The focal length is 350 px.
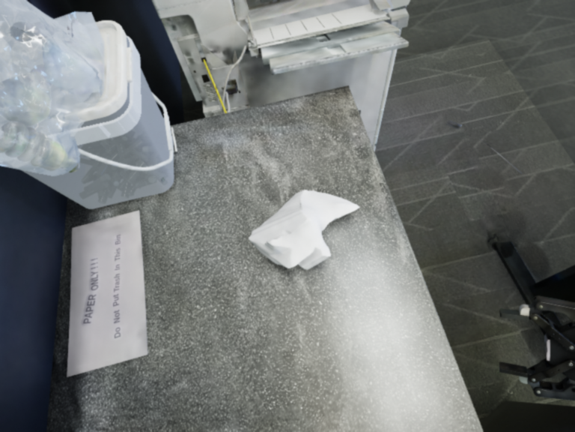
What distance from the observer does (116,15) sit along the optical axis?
123.5 centimetres

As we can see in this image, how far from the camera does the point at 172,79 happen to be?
1.868 meters

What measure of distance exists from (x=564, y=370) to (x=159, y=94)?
162.3 cm

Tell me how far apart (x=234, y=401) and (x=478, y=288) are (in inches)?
47.39

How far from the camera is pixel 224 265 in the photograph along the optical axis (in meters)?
0.619

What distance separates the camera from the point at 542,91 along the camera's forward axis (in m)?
1.772

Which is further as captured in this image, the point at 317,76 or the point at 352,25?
the point at 317,76

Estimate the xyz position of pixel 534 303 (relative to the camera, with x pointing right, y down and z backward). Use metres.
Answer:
(0.373, 0.131, -0.527)

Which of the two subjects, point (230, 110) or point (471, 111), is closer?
point (230, 110)

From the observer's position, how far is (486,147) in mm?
1656

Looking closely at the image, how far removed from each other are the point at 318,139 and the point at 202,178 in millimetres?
250

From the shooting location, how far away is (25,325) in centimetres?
53.6

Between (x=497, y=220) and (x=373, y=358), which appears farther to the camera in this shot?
(x=497, y=220)

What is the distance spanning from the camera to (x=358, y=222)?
63.2cm

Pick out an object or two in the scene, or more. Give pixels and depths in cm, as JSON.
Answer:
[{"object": "printer tray", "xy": [279, 62], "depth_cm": 75.6}, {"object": "flat paper", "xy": [110, 271], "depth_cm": 63.2}, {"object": "crumpled white paper", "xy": [300, 221], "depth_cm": 55.9}]

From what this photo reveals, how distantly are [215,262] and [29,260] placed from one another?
29.9cm

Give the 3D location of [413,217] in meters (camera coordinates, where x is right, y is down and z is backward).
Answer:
(0.557, 0.008, -1.543)

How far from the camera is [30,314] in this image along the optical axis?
0.550 metres
